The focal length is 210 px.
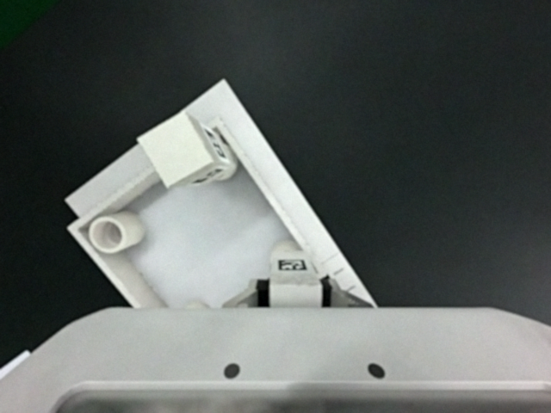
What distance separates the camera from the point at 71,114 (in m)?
0.200

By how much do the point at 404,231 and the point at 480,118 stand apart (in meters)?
0.125

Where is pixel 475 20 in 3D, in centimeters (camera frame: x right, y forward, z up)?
(17.6, 18.7, 16.4)

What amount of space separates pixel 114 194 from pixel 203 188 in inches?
2.82

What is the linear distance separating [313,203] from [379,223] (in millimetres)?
69

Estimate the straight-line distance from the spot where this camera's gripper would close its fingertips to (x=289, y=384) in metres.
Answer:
0.088

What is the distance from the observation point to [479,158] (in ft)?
0.667

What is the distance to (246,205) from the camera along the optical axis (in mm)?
204

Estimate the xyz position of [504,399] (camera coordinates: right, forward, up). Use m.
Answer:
(0.066, 0.061, -0.055)

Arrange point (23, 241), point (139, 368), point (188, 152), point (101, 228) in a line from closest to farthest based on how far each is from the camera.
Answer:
point (139, 368)
point (188, 152)
point (101, 228)
point (23, 241)

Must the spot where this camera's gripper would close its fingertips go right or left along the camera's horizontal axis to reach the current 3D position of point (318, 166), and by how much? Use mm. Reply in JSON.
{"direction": "right", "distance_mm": 30}

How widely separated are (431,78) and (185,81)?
0.739 feet

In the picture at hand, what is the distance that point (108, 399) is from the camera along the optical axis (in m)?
0.061

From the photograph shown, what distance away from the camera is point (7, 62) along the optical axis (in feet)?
0.639

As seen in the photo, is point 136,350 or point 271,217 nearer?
point 136,350

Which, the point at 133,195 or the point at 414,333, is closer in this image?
the point at 414,333

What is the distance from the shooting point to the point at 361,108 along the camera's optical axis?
7.79 inches

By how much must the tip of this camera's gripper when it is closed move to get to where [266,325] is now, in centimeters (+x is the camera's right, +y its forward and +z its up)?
(-1.5, -6.4, 0.9)

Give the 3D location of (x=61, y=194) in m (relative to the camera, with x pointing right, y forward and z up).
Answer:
(-0.213, 0.211, 0.012)

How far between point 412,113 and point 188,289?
277mm

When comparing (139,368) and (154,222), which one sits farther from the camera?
(154,222)

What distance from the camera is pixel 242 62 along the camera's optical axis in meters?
0.193

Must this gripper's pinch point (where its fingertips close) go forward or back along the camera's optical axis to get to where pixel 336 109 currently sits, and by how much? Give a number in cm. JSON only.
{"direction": "forward", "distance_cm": 4.7}

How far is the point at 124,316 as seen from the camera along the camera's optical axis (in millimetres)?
93

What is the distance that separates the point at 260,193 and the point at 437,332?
0.155 metres

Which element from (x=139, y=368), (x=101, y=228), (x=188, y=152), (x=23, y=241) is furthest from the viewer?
(x=23, y=241)

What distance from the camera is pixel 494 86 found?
7.65 inches
